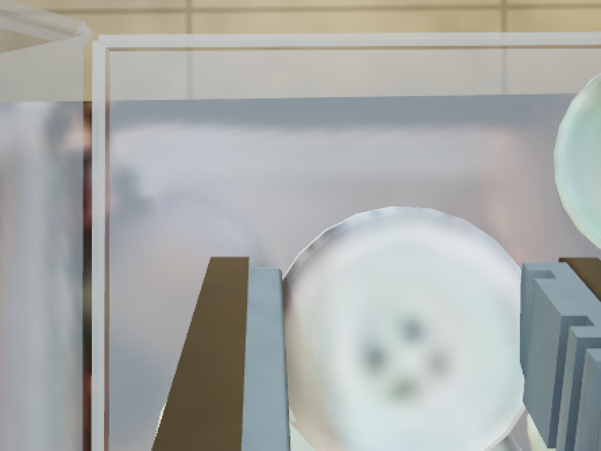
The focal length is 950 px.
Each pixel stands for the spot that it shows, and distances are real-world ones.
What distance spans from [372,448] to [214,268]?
0.073ft

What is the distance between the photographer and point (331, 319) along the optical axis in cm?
8.8

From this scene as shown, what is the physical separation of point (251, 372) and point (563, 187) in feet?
0.239

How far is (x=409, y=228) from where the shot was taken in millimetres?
87

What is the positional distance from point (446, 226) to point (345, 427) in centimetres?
2.1

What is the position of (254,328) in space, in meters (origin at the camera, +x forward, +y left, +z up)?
(0.074, 0.004, -0.008)

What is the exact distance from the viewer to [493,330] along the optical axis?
89mm

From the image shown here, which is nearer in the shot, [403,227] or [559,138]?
[403,227]

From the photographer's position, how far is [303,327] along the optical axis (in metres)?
0.088

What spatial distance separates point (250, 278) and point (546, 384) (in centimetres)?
2.7

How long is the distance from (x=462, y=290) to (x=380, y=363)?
0.033 ft

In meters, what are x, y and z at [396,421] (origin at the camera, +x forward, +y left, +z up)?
(0.089, -0.009, -0.018)

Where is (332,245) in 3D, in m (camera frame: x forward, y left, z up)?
(0.087, -0.003, -0.002)

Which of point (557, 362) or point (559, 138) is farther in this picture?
point (559, 138)

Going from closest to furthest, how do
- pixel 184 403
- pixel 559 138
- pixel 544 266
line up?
pixel 184 403
pixel 544 266
pixel 559 138

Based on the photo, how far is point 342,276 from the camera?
88mm

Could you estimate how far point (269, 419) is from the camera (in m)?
0.061

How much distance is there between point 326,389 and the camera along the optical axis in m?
0.088

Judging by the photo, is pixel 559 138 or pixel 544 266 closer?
pixel 544 266

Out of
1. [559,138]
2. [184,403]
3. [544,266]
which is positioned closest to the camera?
[184,403]

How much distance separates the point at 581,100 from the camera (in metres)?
0.126

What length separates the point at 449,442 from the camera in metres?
0.088
